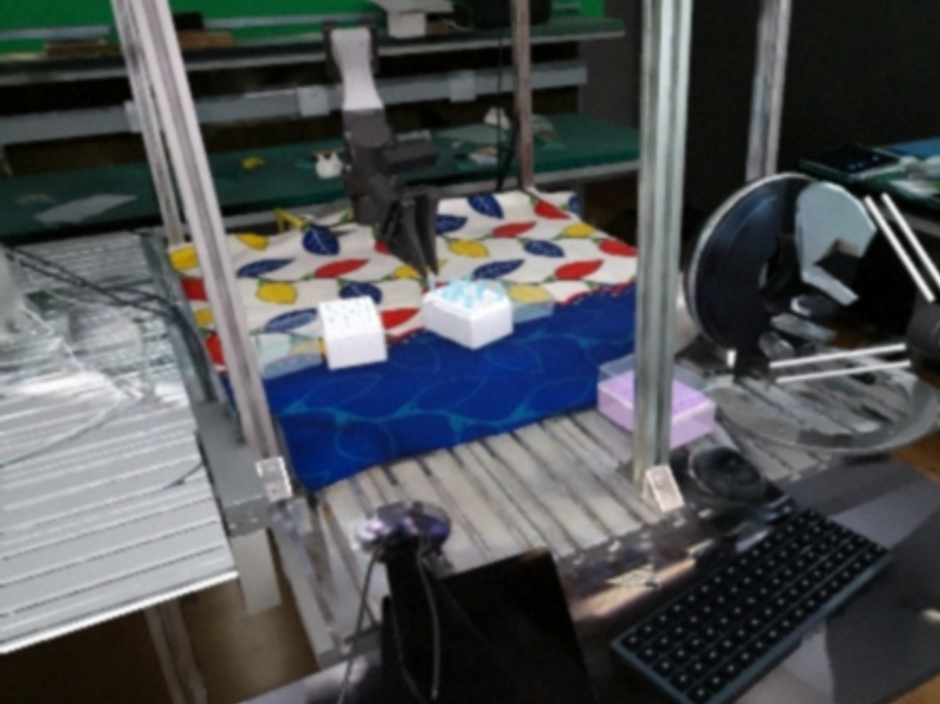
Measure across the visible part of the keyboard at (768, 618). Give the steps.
Physical size ≈ 9.9 cm
Edges: (722, 565), (795, 650)
Size in pixels = √((795 - 722)² + (650 - 565)²) = 112 px
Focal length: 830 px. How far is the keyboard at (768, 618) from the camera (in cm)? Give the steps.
Distance = focal length × physical size / size in pixels = 830 × 9.9 / 112 = 73.4 cm
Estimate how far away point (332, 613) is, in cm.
75.2
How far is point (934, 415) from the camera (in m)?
1.015
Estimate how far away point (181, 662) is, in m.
1.086
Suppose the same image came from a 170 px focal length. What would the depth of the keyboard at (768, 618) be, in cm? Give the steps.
Distance = focal length × physical size / size in pixels = 170 × 9.9 / 112 = 15.0 cm
